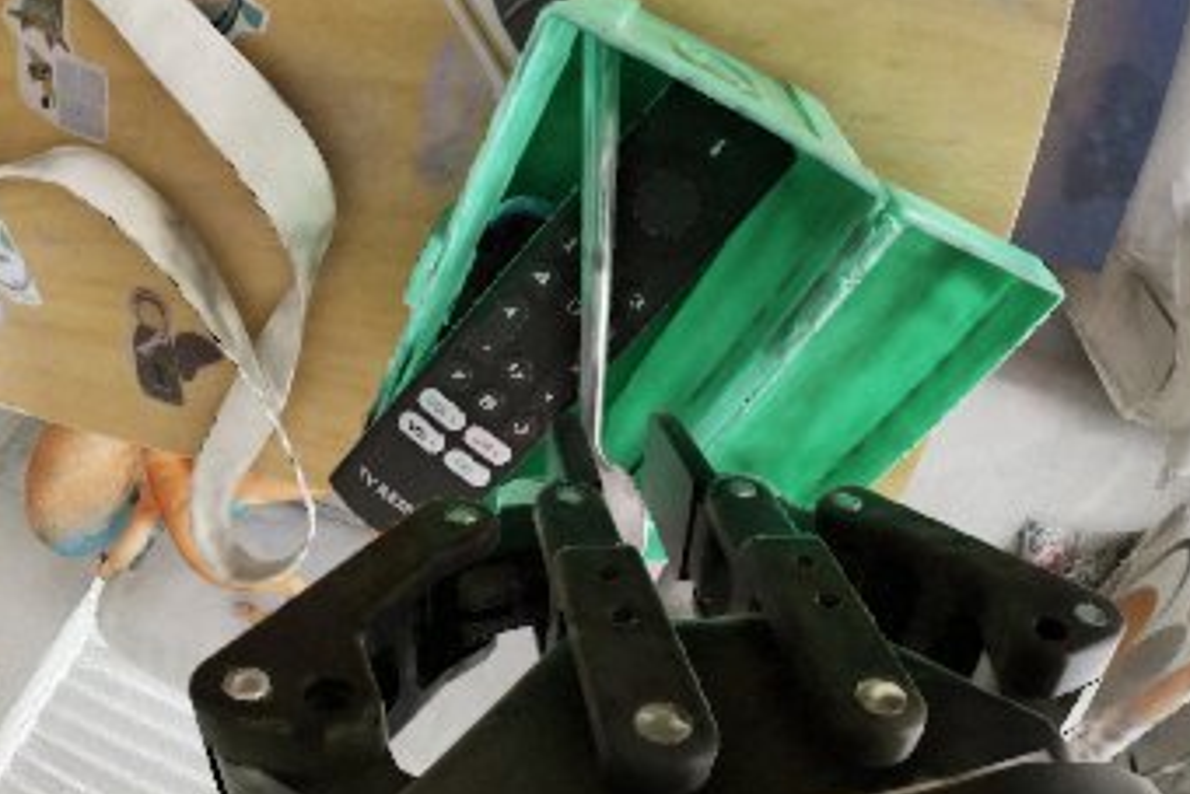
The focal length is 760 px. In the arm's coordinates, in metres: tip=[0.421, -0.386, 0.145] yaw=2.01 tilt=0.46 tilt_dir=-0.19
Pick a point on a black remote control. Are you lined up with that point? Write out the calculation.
Black remote control: at (481, 369)
Where the gripper would land: (645, 280)
Offset right in the picture ≈ -0.036 m
Offset up in the picture ≈ -0.002 m
Picture right, in the arm's axes = (cos(yaw), sin(yaw)) = (cos(2.01), sin(2.01)) = (-0.425, 0.905)
Picture up, in the arm's axes = (-sin(yaw), cos(yaw)) = (-0.905, -0.425)
Move = offset right * picture right + offset up * picture up = -0.036 * (-0.425, 0.905) + (-0.002) * (-0.905, -0.425) = (0.017, -0.032) m
Goal = tip + move = (0.421, -0.386) + (0.017, -0.032) = (0.438, -0.418) m
Distance to move = sqrt(0.017^2 + (-0.032)^2) = 0.036 m
Lined up (within 0.02 m)? 0.036 >= 0.02, so no
